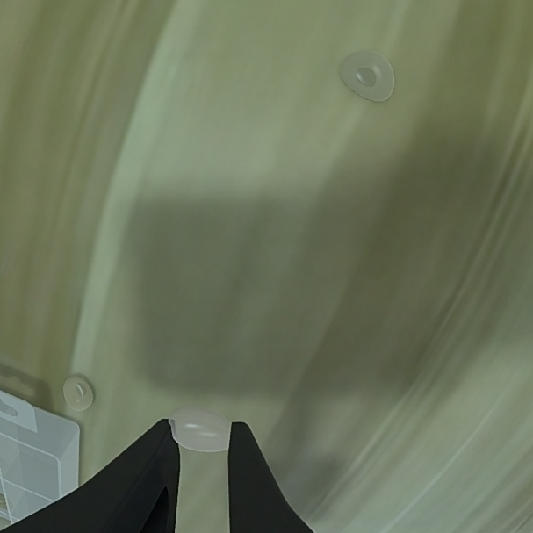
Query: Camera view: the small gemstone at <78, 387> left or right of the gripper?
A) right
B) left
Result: B
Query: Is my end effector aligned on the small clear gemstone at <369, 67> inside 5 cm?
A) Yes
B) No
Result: B
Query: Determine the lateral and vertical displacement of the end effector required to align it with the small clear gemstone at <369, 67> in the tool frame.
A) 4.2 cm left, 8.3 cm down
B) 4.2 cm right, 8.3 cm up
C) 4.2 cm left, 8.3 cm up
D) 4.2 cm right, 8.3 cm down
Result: B
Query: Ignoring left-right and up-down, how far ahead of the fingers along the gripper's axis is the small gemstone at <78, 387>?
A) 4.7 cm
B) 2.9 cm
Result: A
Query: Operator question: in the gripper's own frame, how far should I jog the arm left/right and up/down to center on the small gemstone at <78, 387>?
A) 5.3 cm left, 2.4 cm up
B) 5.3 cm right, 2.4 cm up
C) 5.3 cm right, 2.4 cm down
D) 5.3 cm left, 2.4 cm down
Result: D
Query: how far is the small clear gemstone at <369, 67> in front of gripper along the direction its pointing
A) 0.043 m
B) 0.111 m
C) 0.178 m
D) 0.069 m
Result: A
